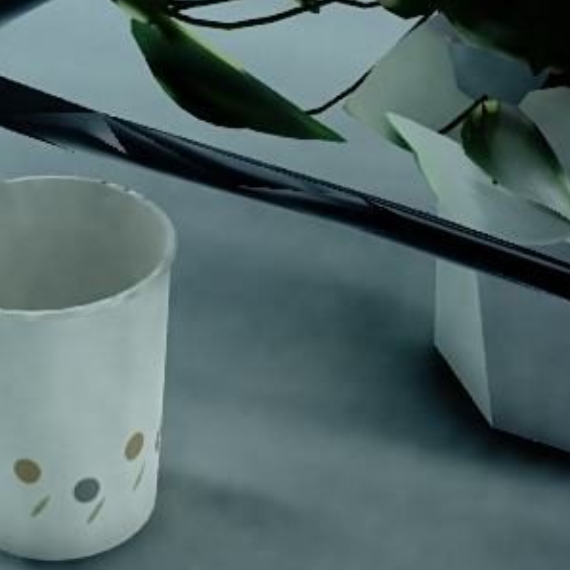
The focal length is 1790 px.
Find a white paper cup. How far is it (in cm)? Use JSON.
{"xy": [77, 465], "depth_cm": 46.2}
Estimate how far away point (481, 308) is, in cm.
51.0
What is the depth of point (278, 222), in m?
0.626
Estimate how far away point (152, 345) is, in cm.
45.7
